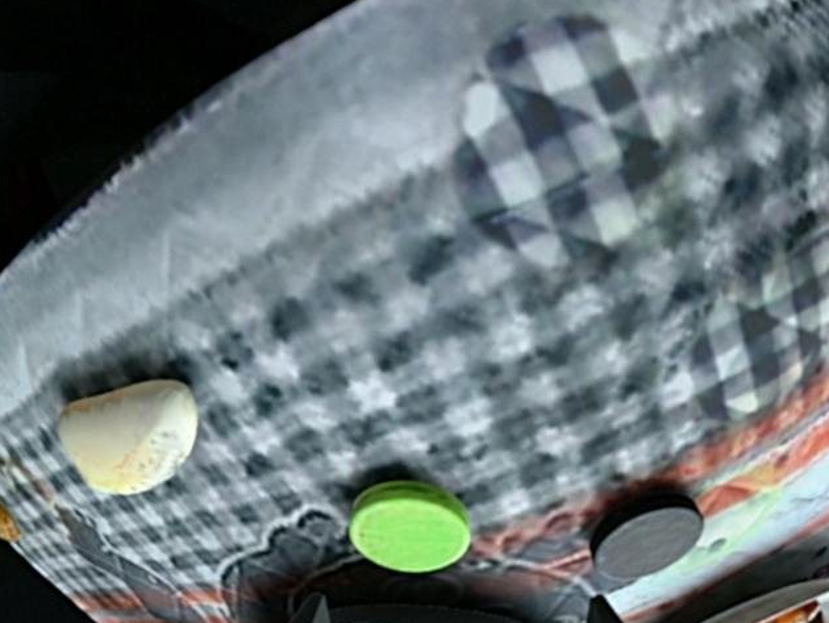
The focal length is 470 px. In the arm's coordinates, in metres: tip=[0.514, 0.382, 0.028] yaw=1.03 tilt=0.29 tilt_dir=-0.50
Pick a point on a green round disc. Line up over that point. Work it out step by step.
Green round disc: at (394, 524)
Where the gripper would land: (456, 469)
Error right in the image ≈ -0.020 m
Error up in the image ≈ -0.018 m
Image right, in the arm's axes = (cos(yaw), sin(yaw)) = (cos(1.03), sin(1.03)) = (0.515, 0.857)
Image up, in the arm's axes = (-sin(yaw), cos(yaw)) = (-0.857, 0.515)
Move = error right × image right + error up × image up = -0.020 × (0.515, 0.857) + (-0.018) × (-0.857, 0.515) = (0.005, -0.026) m
Target = tip + move = (0.514, 0.382) + (0.005, -0.026) = (0.519, 0.356) m
Length of the move = √(0.005² + (-0.026)²) = 0.026 m
Lined up before the move (within 0.02 m)? 0.026 ≥ 0.02, so no
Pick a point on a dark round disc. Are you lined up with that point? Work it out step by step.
Dark round disc: at (648, 520)
Where the gripper would land: (456, 469)
Error right in the image ≈ 0.065 m
Error up in the image ≈ -0.023 m
Image right, in the arm's axes = (cos(yaw), sin(yaw)) = (cos(1.03), sin(1.03)) = (0.515, 0.857)
Image up, in the arm's axes = (-sin(yaw), cos(yaw)) = (-0.857, 0.515)
Move = error right × image right + error up × image up = 0.065 × (0.515, 0.857) + (-0.023) × (-0.857, 0.515) = (0.053, 0.044) m
Target = tip + move = (0.514, 0.382) + (0.053, 0.044) = (0.567, 0.426) m
Length of the move = √(0.053² + 0.044²) = 0.069 m
Lined up (within 0.02 m)? 0.069 ≥ 0.02, so no
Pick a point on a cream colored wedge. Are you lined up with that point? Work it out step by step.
Cream colored wedge: at (115, 441)
Where the gripper would land: (456, 469)
Error right in the image ≈ -0.109 m
Error up in the image ≈ 0.013 m
Image right, in the arm's axes = (cos(yaw), sin(yaw)) = (cos(1.03), sin(1.03)) = (0.515, 0.857)
Image up, in the arm's axes = (-sin(yaw), cos(yaw)) = (-0.857, 0.515)
Move = error right × image right + error up × image up = -0.109 × (0.515, 0.857) + 0.013 × (-0.857, 0.515) = (-0.067, -0.087) m
Target = tip + move = (0.514, 0.382) + (-0.067, -0.087) = (0.447, 0.295) m
Length of the move = √((-0.067)² + (-0.087)²) = 0.110 m
Lined up (within 0.02 m)? 0.110 ≥ 0.02, so no
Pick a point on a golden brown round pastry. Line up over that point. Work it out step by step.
Golden brown round pastry: at (11, 526)
Where the gripper would land: (456, 469)
Error right in the image ≈ -0.260 m
Error up in the image ≈ -0.085 m
Image right, in the arm's axes = (cos(yaw), sin(yaw)) = (cos(1.03), sin(1.03)) = (0.515, 0.857)
Image up, in the arm's axes = (-sin(yaw), cos(yaw)) = (-0.857, 0.515)
Move = error right × image right + error up × image up = -0.260 × (0.515, 0.857) + (-0.085) × (-0.857, 0.515) = (-0.061, -0.267) m
Target = tip + move = (0.514, 0.382) + (-0.061, -0.267) = (0.453, 0.115) m
Length of the move = √((-0.061)² + (-0.267)²) = 0.274 m
Lined up before the move (within 0.02 m)? 0.274 ≥ 0.02, so no
